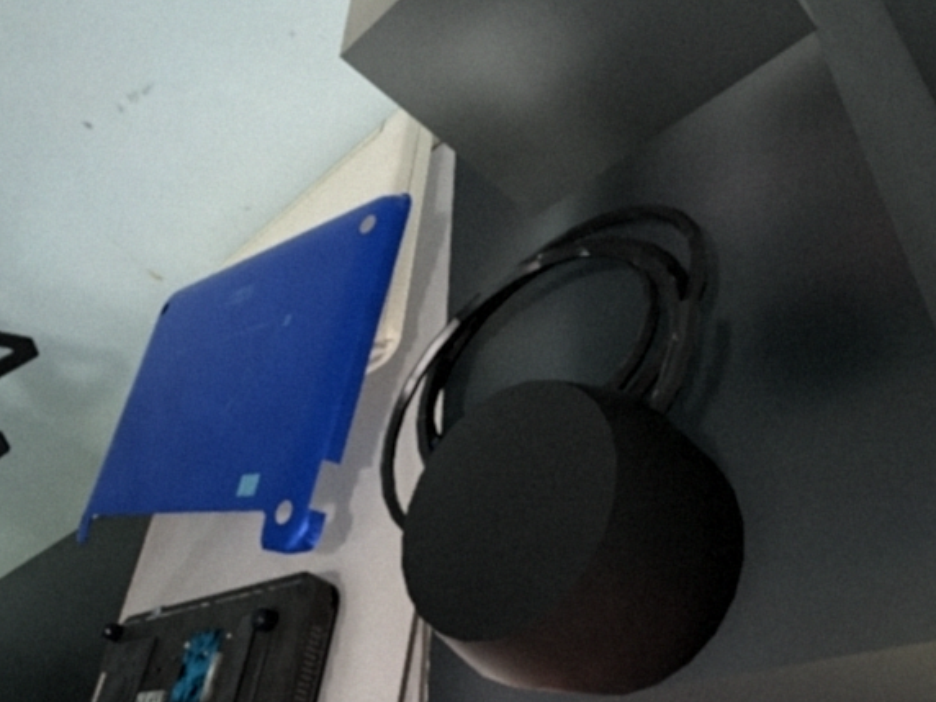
The span of the black round gadget at column 521, row 517 from edge to edge is 0.067 m.
